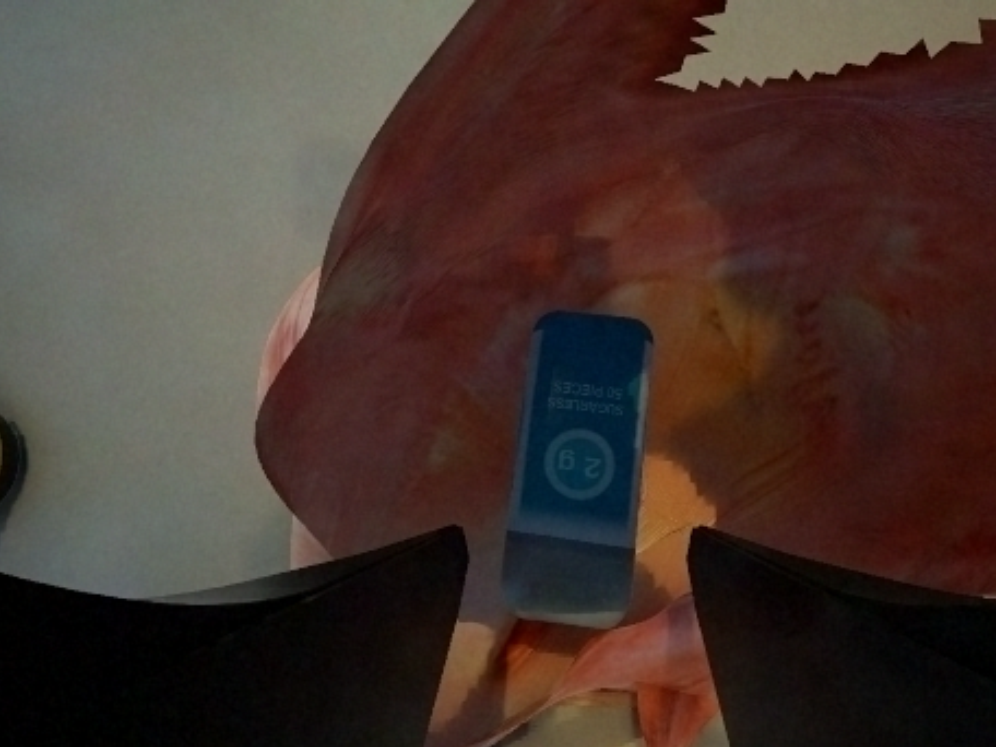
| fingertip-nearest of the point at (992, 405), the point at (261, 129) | point at (992, 405) |
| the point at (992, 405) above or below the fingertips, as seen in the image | above |
